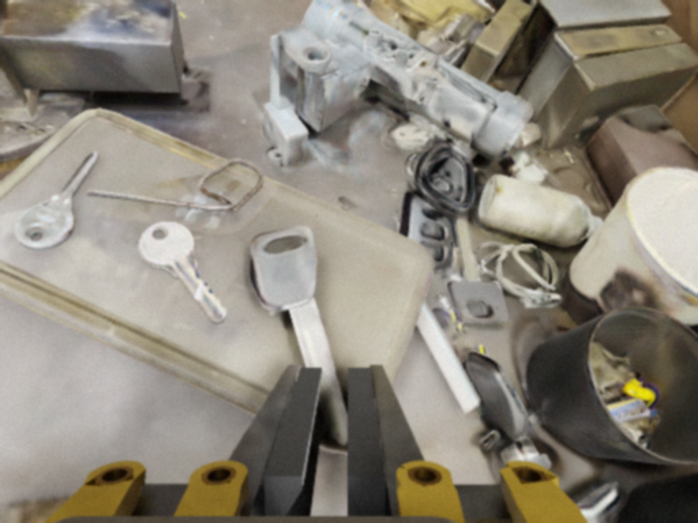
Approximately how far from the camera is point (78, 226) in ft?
0.640

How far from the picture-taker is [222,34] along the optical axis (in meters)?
0.328

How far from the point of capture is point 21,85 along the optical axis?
246mm

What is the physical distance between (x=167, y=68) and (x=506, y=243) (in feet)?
0.722

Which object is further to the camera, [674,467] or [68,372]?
[674,467]

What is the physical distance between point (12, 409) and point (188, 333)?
0.084 metres

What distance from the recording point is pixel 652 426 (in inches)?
8.71

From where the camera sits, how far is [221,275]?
0.195 meters

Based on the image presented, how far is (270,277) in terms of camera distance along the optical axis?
0.175 meters

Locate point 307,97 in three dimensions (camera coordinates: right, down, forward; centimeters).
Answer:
(-2.4, -9.7, 26.7)

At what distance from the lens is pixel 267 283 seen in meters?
0.173

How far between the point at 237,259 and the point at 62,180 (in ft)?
0.290

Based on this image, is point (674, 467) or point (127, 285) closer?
point (127, 285)

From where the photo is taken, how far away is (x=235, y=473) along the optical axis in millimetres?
80

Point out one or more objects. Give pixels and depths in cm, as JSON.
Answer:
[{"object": "silver key", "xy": [37, 222], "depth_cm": 19.0}, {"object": "key fob", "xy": [411, 217], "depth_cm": 26.9}, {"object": "dark grey cup", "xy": [584, 420], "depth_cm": 19.5}]

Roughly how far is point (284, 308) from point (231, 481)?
0.094m

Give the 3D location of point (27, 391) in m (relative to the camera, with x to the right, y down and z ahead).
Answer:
(-0.137, 0.055, 0.193)

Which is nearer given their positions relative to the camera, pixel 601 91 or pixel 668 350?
pixel 668 350
